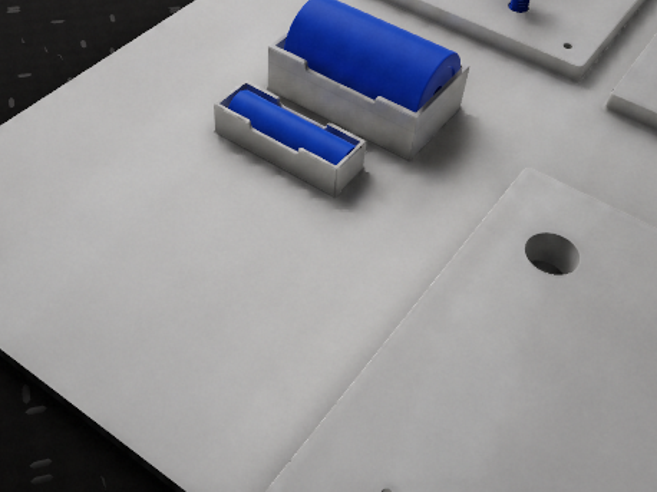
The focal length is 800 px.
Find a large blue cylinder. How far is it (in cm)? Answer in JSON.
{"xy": [399, 75], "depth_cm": 28.0}
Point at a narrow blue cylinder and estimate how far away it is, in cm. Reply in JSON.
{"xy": [333, 152], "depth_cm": 27.3}
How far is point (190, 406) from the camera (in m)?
0.222
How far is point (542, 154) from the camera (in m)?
0.298
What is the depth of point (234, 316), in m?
0.243
